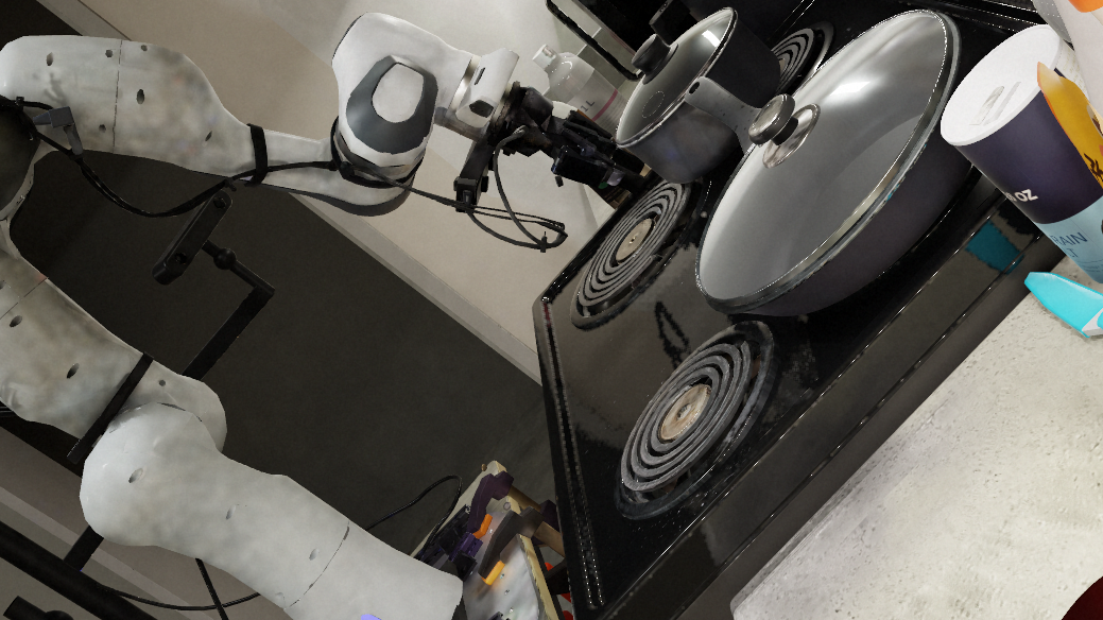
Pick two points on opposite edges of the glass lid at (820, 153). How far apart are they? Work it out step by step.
Real size: about 26.4 cm
Edges: (702, 295), (937, 13)
Size in the image = sqrt((937 - 702)^2 + (295 - 13)^2) = 367 px
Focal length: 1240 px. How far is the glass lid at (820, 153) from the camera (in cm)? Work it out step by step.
Distance from the camera = focal length * real size / size in the image = 1240 * 26.4 / 367 = 89.2 cm
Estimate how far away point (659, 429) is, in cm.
99.3
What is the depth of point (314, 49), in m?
2.306
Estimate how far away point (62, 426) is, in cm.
121.6
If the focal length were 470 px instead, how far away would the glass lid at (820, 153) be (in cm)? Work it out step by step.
Distance from the camera = focal length * real size / size in the image = 470 * 26.4 / 367 = 33.8 cm
